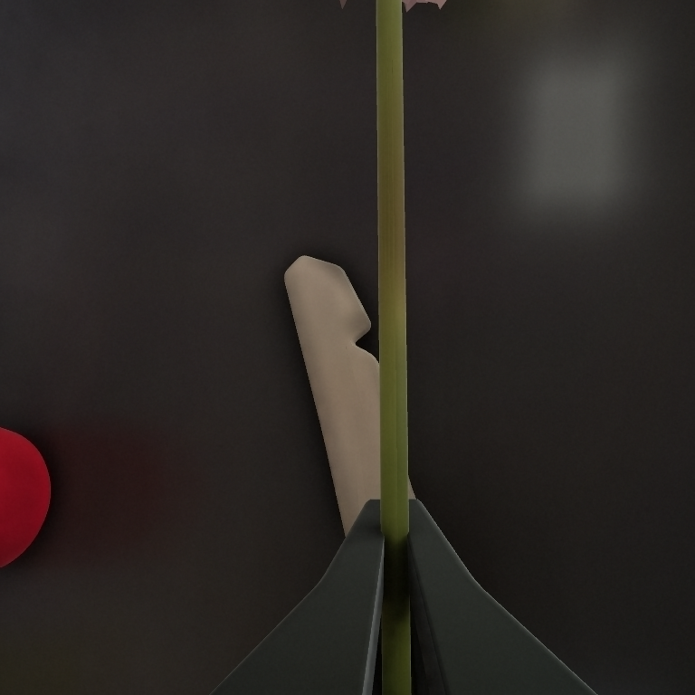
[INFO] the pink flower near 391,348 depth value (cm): 9.2
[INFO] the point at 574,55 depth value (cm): 23.1
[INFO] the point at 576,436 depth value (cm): 19.9
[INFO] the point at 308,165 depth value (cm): 23.9
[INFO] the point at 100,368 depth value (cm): 23.4
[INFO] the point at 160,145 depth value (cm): 25.3
